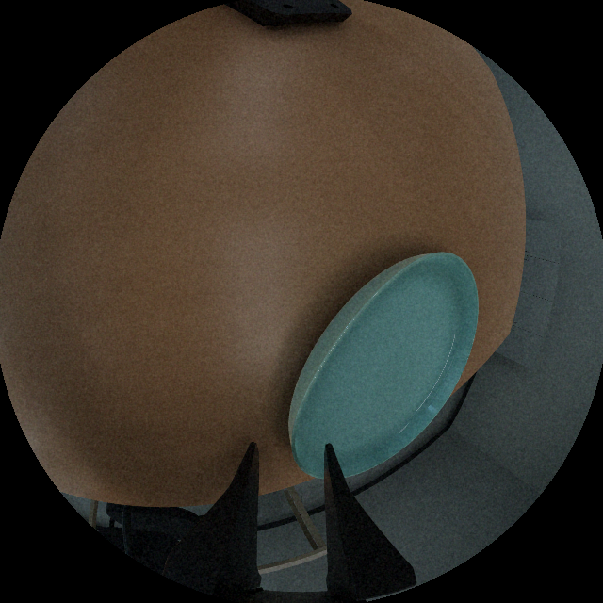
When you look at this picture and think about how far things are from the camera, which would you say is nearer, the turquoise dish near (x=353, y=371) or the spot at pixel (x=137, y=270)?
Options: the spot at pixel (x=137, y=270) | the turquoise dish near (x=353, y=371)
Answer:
the spot at pixel (x=137, y=270)
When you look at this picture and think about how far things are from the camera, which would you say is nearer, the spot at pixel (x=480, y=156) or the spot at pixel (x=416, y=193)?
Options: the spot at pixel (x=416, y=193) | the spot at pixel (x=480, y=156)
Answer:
the spot at pixel (x=416, y=193)
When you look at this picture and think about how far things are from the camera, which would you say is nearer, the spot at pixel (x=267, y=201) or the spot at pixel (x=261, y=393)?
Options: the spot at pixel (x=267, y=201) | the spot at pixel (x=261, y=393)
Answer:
the spot at pixel (x=267, y=201)
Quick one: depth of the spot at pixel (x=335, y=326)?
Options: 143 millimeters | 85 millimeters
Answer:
85 millimeters
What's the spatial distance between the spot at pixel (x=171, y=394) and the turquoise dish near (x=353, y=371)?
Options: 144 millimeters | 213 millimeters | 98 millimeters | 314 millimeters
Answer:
98 millimeters
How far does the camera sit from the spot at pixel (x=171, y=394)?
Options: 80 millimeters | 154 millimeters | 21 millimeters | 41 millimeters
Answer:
80 millimeters
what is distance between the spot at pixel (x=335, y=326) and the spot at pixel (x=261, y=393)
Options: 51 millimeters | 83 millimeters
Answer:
51 millimeters
